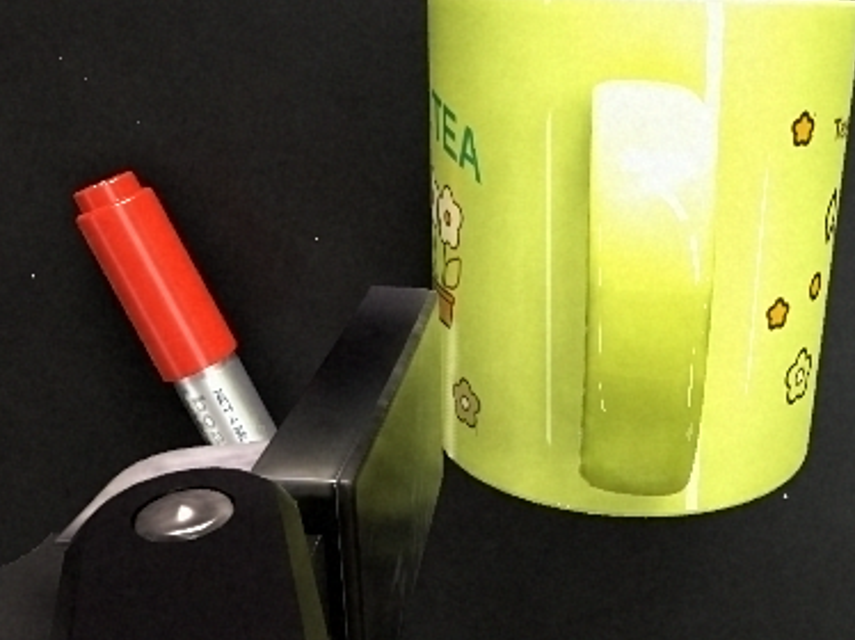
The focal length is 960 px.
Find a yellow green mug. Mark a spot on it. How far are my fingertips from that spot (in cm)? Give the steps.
Where the fingertips would meet: at (685, 376), depth ≈ 10.2 cm
Yellow green mug: at (666, 204), depth ≈ 12.9 cm
Ahead = object depth - fingertip depth = 12.9 - 10.2 = 2.7 cm
Right of the fingertips ≈ 0.1 cm
Down from the fingertips ≈ -2.1 cm
Total distance = sqrt(ahead^2 + right^2 + down^2) = sqrt(2.7^2 + 0.1^2 + (-2.1)^2) = 3.4 cm
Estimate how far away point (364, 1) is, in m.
0.23
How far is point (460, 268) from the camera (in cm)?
18.4
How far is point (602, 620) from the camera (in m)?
0.28
